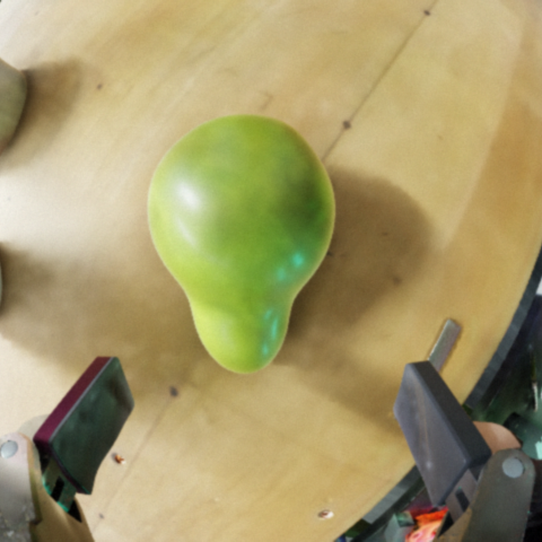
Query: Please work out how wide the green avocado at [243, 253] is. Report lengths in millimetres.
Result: 54 mm
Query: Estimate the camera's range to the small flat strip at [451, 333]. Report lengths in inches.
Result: Roughly 5.1 in.
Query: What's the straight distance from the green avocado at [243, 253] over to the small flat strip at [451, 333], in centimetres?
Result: Around 11.8 cm.
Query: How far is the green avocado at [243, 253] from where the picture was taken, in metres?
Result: The green avocado at [243, 253] sits about 0.073 m away.
